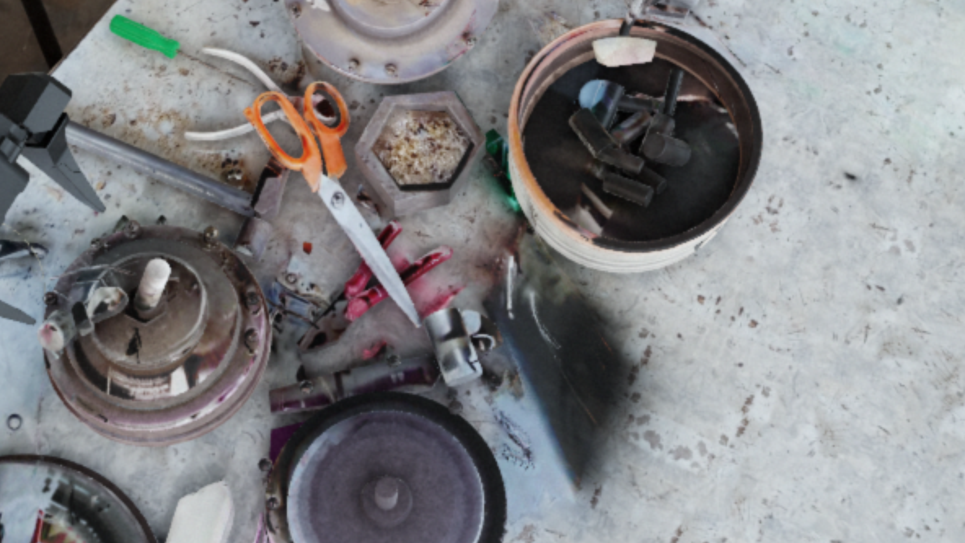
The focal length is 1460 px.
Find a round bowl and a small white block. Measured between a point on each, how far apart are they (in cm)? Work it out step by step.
Round bowl: pixel (634, 131), depth ≈ 126.0 cm
Small white block: pixel (194, 540), depth ≈ 117.3 cm
Offset in the image plane ≈ 49.7 cm
Depth offset = 126.0 - 117.3 = 8.7 cm
Straight-line distance = √(offset in the image plane² + depth offset²) = √(49.7² + 8.7²) = 50.5 cm
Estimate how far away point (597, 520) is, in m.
1.218
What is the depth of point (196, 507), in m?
1.181
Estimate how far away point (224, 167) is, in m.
1.316
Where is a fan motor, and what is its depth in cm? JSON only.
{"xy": [398, 512], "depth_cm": 112.6}
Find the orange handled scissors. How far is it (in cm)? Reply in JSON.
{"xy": [348, 214], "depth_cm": 127.5}
